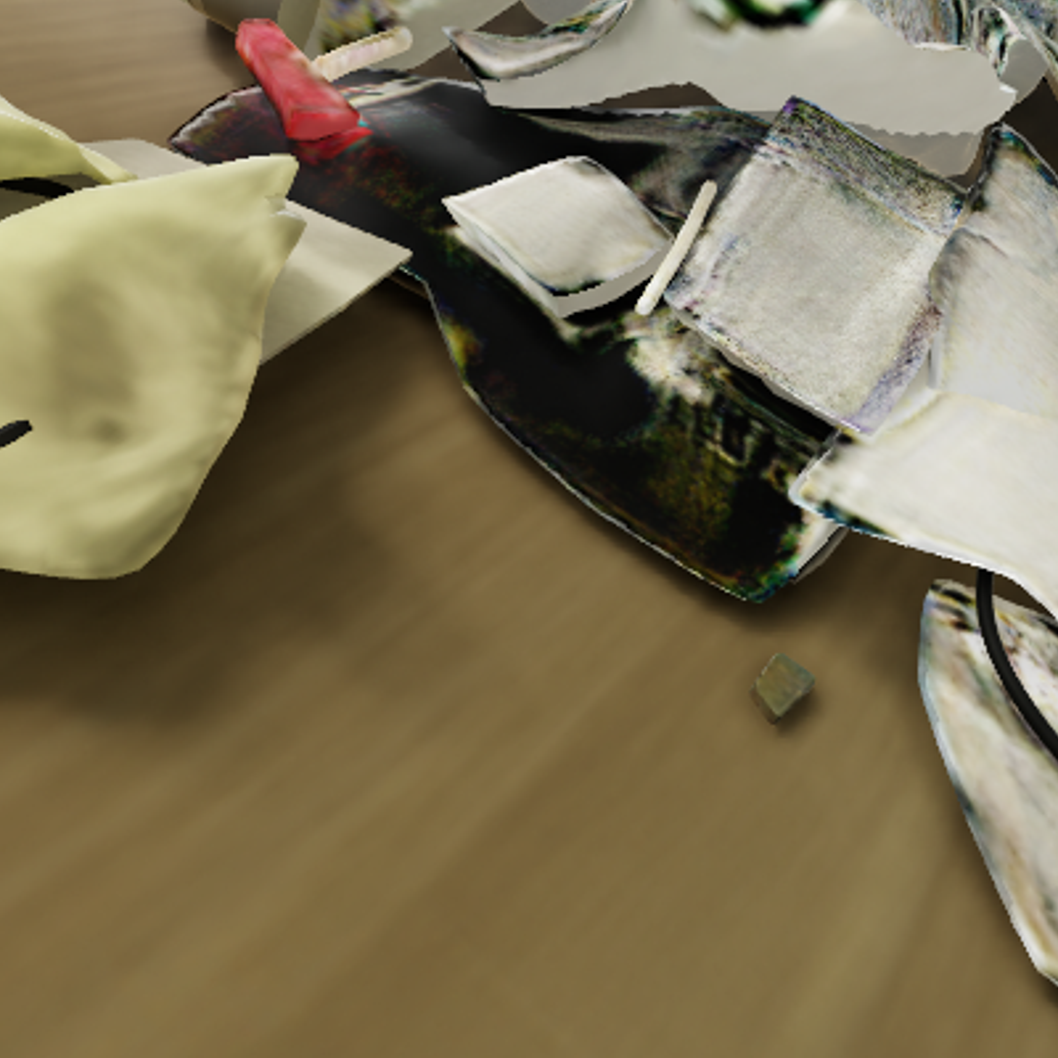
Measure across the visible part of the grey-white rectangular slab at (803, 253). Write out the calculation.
Physical span ~ 10.0 cm
Endpoints: (698, 193), (938, 330)
Apparent span = sqrt((938 - 698)**2 + (330 - 193)**2) = 276 px
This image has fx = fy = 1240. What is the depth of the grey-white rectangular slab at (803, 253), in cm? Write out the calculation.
Distance from the camera = focal length * physical span / apparent span = 1240 * 10.0 / 276 = 44.9 cm
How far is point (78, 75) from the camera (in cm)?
44.6
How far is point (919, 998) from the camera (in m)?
0.28
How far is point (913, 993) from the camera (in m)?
0.28
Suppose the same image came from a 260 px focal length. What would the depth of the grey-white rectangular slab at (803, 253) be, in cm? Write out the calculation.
Distance from the camera = focal length * physical span / apparent span = 260 * 10.0 / 276 = 9.4 cm
